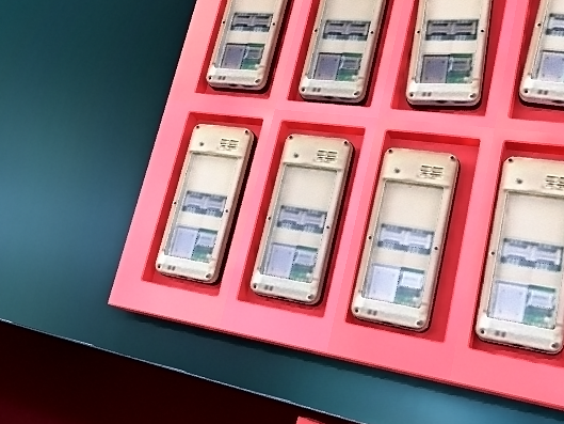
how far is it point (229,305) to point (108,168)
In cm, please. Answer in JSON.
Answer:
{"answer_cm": 17.6}
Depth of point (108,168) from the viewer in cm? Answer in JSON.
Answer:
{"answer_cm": 58.9}
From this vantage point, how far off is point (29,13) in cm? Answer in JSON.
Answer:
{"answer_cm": 67.2}
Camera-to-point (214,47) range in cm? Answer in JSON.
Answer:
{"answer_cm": 55.4}
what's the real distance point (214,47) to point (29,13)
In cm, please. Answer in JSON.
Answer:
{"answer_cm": 22.5}
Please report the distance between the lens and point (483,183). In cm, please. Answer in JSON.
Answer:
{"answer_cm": 45.5}
